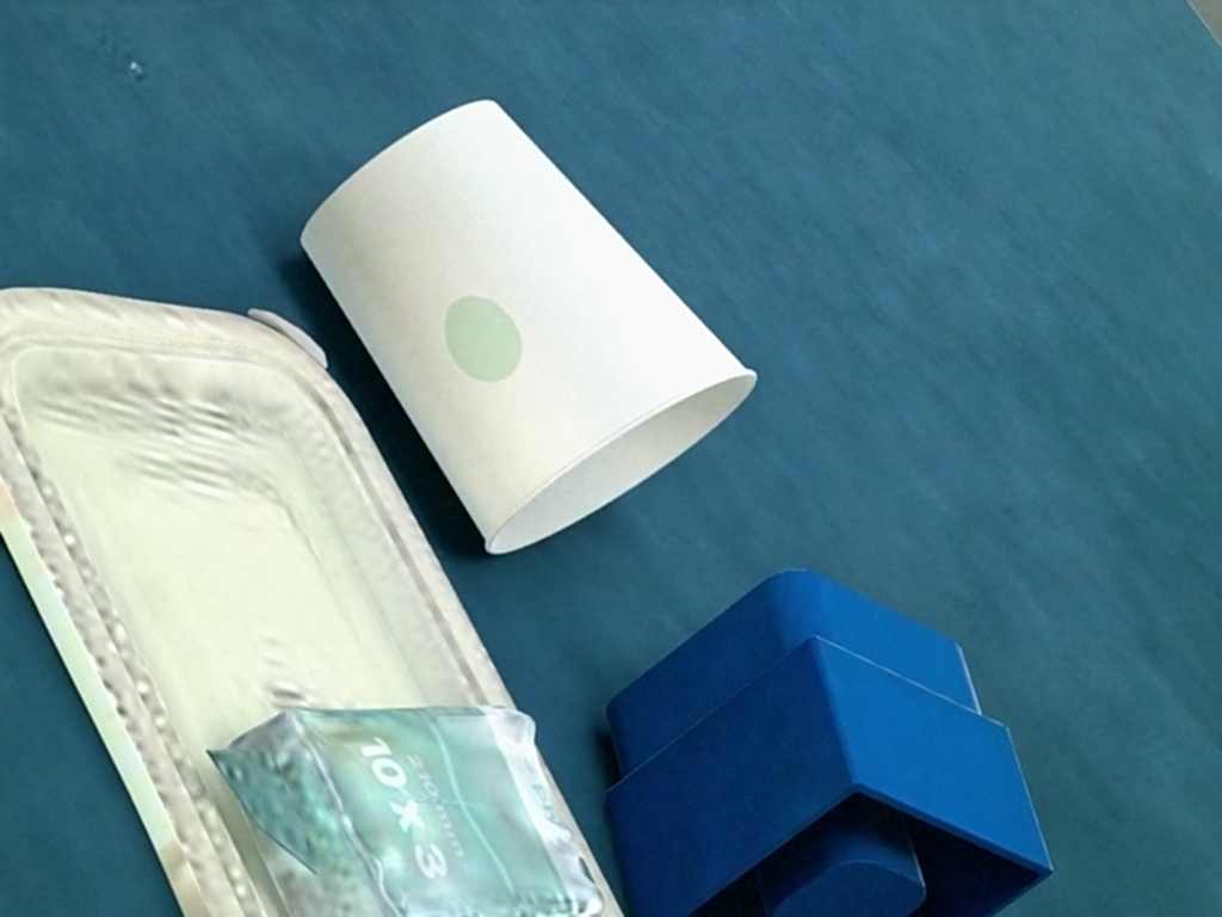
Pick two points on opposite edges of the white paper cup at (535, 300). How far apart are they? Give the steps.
True size ≈ 5.9 cm
Endpoints: (392, 389), (627, 244)
Size in the image = √((627 - 392)² + (389 - 244)²) = 276 px
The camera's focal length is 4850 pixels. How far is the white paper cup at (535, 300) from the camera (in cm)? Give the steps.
Depth = focal length × true size / size in the image = 4850 × 5.9 / 276 = 103.7 cm
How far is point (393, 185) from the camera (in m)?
1.022
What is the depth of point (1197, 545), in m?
1.317
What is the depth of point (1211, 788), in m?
1.232
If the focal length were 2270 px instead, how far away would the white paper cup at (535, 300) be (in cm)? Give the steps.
Depth = focal length × true size / size in the image = 2270 × 5.9 / 276 = 48.5 cm
